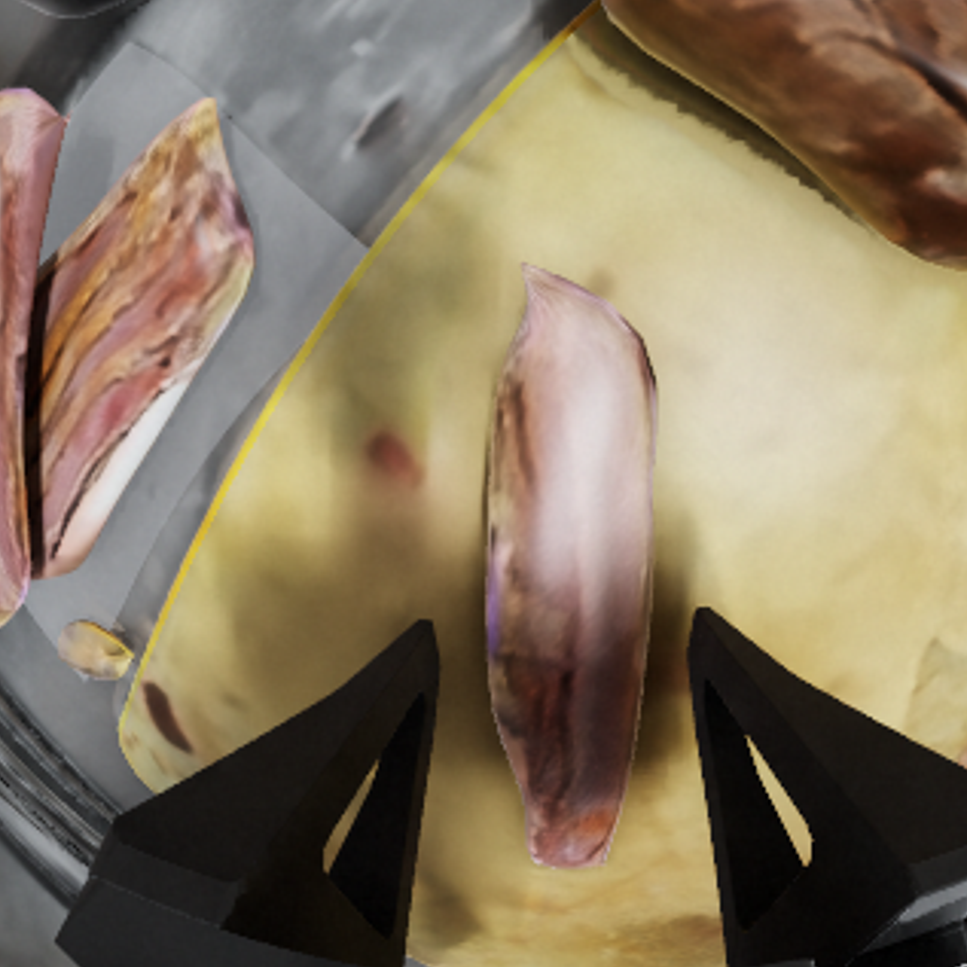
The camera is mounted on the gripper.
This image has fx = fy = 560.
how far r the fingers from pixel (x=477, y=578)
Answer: 2.3 centimetres.
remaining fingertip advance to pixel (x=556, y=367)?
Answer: 1.5 centimetres.
